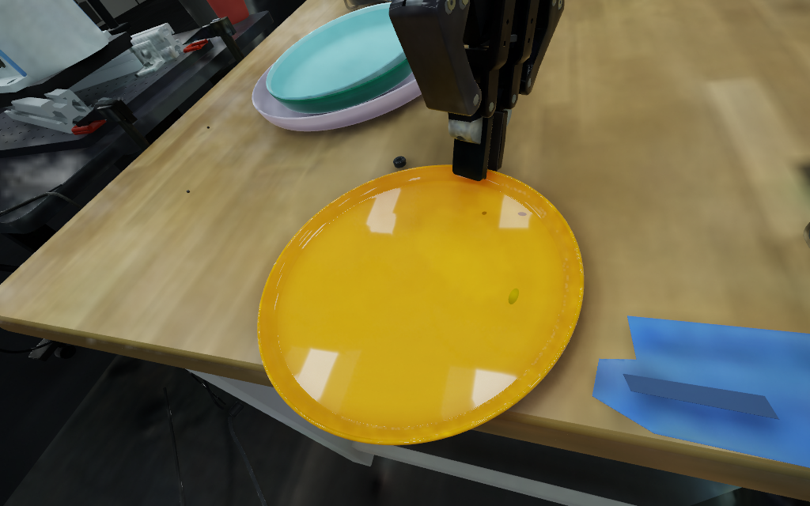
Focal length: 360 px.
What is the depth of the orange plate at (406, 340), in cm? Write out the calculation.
Actual size: about 17.3 cm
Opposite edges: (269, 380), (570, 229)
Size in the image = sqrt((570 - 269)^2 + (380 - 229)^2) = 337 px
Depth = focal length * actual size / size in the image = 360 * 17.3 / 337 = 18.5 cm
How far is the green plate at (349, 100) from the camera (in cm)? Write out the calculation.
Actual size: about 13.1 cm
Opposite edges: (284, 105), (409, 75)
Size in the image = sqrt((409 - 284)^2 + (105 - 75)^2) = 129 px
Depth = focal length * actual size / size in the image = 360 * 13.1 / 129 = 36.6 cm
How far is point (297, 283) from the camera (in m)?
0.225
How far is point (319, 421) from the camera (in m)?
0.158
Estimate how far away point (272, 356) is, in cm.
19.0
